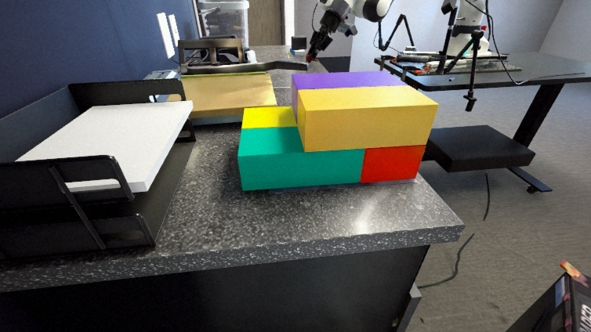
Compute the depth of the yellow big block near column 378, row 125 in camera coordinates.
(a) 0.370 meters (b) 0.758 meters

(a)

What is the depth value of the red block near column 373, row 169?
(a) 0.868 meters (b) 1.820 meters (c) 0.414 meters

(c)

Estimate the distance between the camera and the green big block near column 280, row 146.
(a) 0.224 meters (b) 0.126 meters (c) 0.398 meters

(c)

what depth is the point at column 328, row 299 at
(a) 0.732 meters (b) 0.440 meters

(b)

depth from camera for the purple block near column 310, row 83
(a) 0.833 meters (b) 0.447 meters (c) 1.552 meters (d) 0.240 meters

(b)

